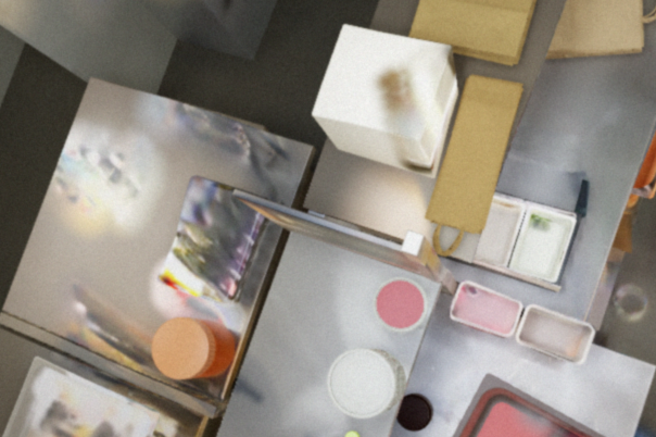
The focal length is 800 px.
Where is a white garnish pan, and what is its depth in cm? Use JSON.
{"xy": [535, 252], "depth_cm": 187.0}
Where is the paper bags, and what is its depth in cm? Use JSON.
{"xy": [470, 179], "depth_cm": 148.4}
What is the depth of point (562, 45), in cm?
188.7
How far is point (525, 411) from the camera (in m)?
1.87
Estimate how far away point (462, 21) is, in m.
1.51
